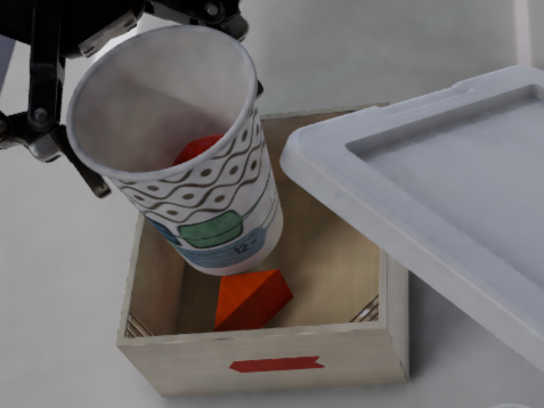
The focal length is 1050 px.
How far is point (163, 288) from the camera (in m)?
0.556
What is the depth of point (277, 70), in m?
0.669
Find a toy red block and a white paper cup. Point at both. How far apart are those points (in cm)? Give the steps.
Toy red block: at (234, 311), depth ~ 53.0 cm
White paper cup: at (200, 219), depth ~ 49.1 cm
Difference in the image plane ~ 5.1 cm
Depth difference = 53.0 - 49.1 = 3.9 cm
Distance = sqrt(difference in the image plane**2 + depth difference**2) = sqrt(5.1**2 + 3.9**2) = 6.4 cm
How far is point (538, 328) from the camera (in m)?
0.396
